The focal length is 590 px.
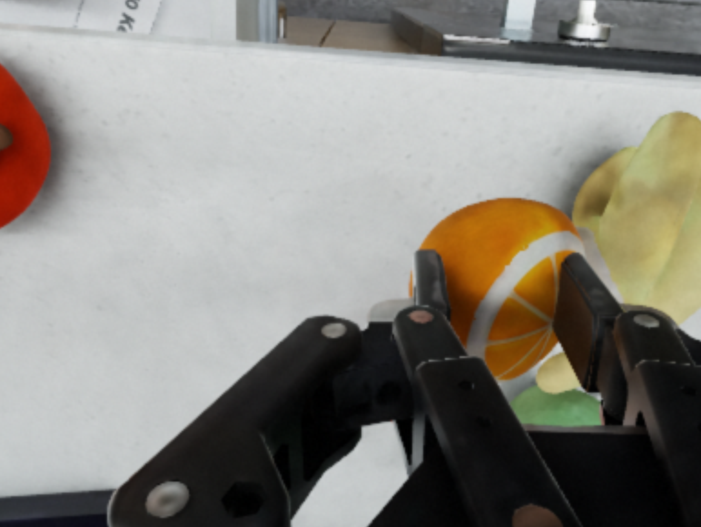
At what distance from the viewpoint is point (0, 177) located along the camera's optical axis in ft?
0.73

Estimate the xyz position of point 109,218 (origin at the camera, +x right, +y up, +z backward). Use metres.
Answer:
(-0.109, 0.021, -0.274)

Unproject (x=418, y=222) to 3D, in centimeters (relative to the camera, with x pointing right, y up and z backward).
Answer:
(3.2, 2.0, -27.3)

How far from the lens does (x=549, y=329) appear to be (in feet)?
0.55

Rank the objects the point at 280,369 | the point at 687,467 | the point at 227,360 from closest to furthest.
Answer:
the point at 687,467 → the point at 280,369 → the point at 227,360

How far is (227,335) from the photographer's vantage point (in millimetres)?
300

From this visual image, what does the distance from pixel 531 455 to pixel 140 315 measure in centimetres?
24.7

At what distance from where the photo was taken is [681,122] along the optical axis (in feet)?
0.66

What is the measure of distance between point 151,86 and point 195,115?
2.1 cm

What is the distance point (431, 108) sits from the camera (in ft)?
0.82

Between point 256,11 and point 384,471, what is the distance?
0.28 meters

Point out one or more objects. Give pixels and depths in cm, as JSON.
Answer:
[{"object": "oven knob", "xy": [585, 24], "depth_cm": 40.4}]

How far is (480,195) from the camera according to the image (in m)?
0.27

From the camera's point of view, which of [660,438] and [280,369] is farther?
[280,369]

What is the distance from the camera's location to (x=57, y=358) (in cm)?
30.6

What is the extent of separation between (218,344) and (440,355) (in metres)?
0.21

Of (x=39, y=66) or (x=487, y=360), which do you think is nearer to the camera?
(x=487, y=360)

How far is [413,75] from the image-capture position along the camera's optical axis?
24.5cm
